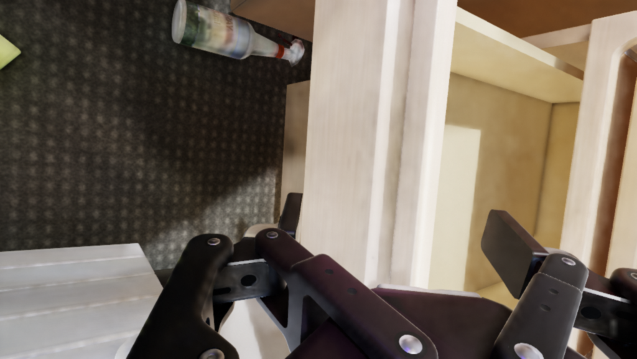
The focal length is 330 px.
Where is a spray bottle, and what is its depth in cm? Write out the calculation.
Position in the image: (223, 33)
Endpoints: (172, 18), (299, 60)
Size in the image = sqrt((299 - 172)^2 + (60 - 18)^2) = 134 px
Real size ≈ 29.8 cm
Depth = focal length * real size / size in the image = 330 * 29.8 / 134 = 73.4 cm
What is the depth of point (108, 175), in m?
0.686
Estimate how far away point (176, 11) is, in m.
0.684
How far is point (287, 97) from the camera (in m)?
0.804
